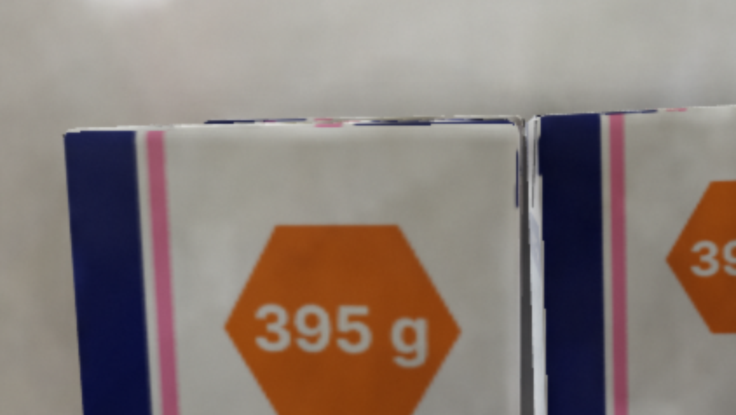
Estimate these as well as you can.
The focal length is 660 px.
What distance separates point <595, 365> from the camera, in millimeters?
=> It's about 120mm away.
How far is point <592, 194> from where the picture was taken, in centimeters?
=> I'd estimate 11.6cm.
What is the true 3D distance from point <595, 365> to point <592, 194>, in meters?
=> About 0.032m apart.
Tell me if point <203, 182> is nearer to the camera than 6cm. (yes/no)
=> No.
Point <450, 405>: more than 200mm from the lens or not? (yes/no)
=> No.
